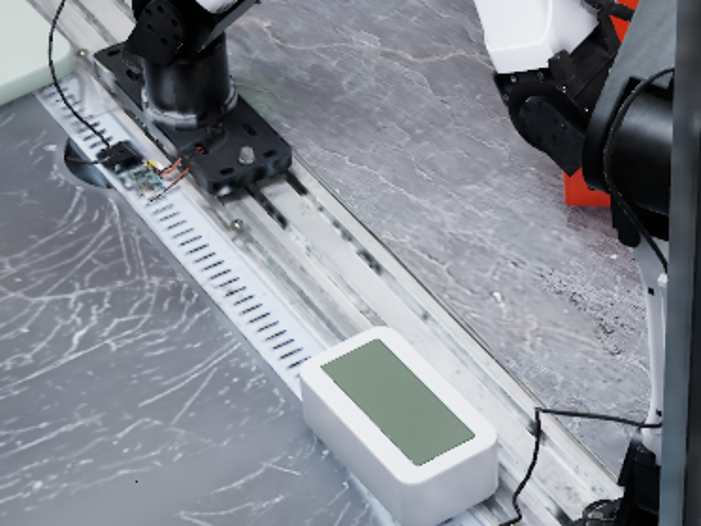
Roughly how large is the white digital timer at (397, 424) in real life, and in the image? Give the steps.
Real size ≈ 14.2 cm
Edge pixels: (328, 349), (473, 505)
Size in the image = √((473 - 328)² + (505 - 349)²) = 213 px
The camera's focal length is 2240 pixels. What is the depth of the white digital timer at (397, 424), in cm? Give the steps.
Depth = focal length × real size / size in the image = 2240 × 14.2 / 213 = 149.3 cm
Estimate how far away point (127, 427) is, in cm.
147.8
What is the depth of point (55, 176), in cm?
167.3
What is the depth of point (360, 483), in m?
1.43
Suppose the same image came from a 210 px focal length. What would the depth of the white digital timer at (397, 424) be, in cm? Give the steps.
Depth = focal length × real size / size in the image = 210 × 14.2 / 213 = 14.0 cm
